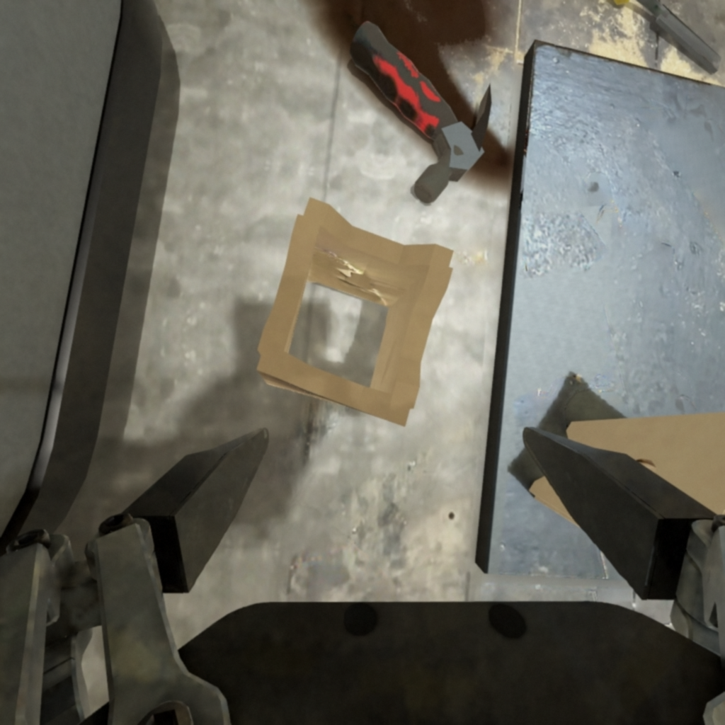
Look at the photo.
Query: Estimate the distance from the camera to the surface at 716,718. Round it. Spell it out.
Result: One inch
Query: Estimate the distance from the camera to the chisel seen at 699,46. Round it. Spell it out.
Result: Fifteen inches
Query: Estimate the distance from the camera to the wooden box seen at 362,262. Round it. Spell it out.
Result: Seven inches
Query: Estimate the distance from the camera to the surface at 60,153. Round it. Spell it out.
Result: Seven inches
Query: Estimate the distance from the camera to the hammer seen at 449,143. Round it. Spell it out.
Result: Thirteen inches
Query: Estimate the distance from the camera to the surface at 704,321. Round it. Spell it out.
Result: Fourteen inches
